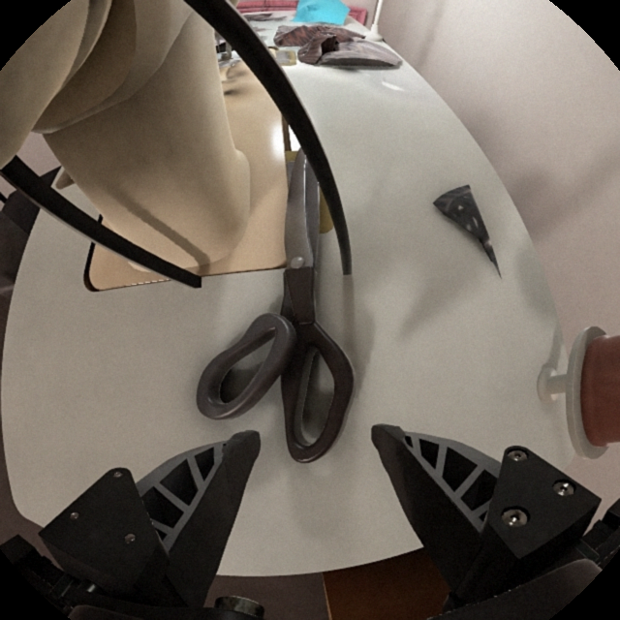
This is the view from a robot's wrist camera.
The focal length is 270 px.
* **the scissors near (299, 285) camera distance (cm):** 15.7
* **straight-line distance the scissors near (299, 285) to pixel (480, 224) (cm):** 16.6
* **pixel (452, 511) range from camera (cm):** 4.2
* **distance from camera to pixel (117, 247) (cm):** 11.1
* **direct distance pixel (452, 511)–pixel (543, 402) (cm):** 20.4
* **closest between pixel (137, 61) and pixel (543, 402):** pixel (137, 61)
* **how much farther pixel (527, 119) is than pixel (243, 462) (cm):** 16.7
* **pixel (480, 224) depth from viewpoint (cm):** 19.2
